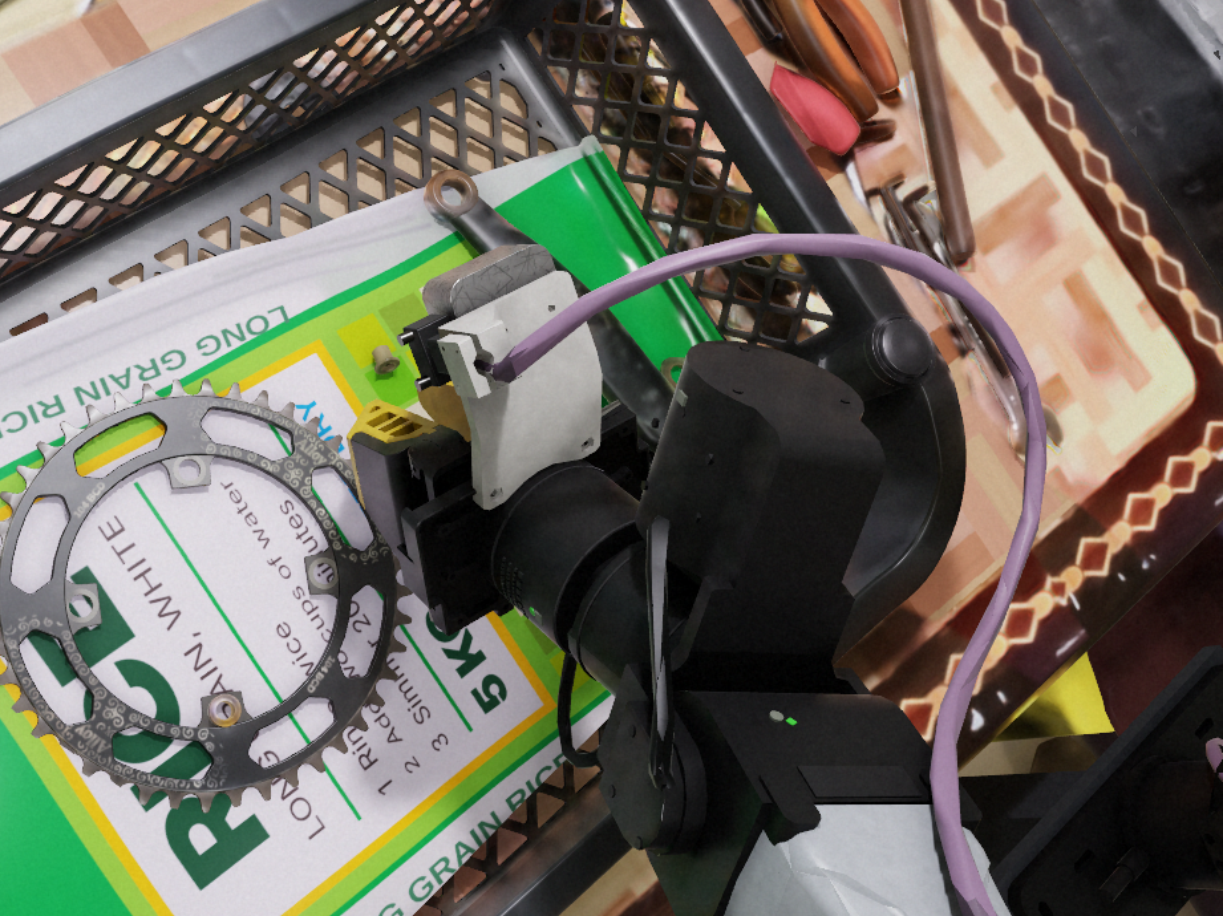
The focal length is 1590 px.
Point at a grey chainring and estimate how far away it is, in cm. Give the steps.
Pixel: (349, 570)
Opposite edges: (98, 409), (271, 784)
Apparent span = √((271 − 98)² + (784 − 409)²) = 413 px
True span ≈ 16.5 cm
Depth = focal length × true span ÷ apparent span = 1590 × 16.5 ÷ 413 = 63.5 cm
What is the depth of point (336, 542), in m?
0.66
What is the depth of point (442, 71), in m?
0.74
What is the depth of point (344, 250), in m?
0.70
